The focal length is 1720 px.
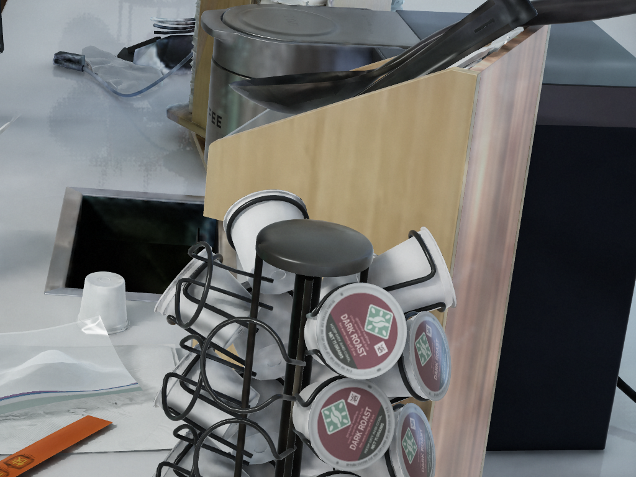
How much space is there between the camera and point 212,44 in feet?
6.55

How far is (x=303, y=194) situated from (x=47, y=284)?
60.7 cm

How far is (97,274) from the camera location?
62.91 inches

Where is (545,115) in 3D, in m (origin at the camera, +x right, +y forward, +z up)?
(0.177, 1.334, 0.095)

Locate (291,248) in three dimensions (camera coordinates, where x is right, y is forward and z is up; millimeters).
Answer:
(-14, 934, -6)

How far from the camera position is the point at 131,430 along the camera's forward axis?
4.644 ft

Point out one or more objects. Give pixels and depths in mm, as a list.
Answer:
- clear zip bag [71,345]: 1507 mm
- coffee pod carousel [330,256]: 931 mm

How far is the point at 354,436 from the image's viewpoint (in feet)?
3.01

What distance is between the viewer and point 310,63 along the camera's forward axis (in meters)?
1.37

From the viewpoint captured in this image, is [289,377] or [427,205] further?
[427,205]

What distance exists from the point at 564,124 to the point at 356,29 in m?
0.20

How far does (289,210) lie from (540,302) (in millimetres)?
444

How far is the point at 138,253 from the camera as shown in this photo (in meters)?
2.04

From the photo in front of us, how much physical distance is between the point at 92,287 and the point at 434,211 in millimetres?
563

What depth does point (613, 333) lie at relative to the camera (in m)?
1.42

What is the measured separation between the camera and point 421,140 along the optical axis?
108.0 centimetres

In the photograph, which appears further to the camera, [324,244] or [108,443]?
[108,443]

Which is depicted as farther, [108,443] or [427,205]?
[108,443]
